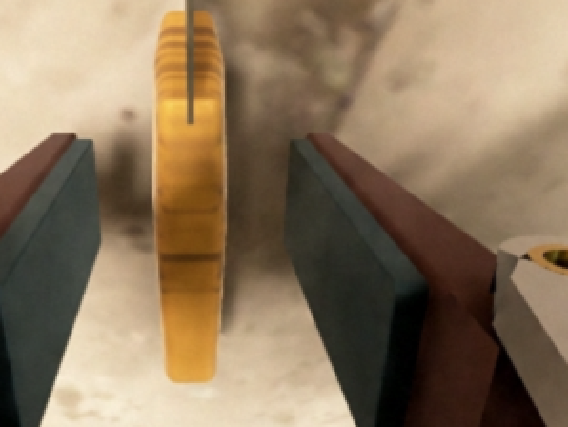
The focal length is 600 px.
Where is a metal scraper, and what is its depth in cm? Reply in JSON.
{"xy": [191, 56], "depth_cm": 9.0}
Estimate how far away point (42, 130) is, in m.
0.147
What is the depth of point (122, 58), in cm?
13.5
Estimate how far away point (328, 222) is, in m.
0.076
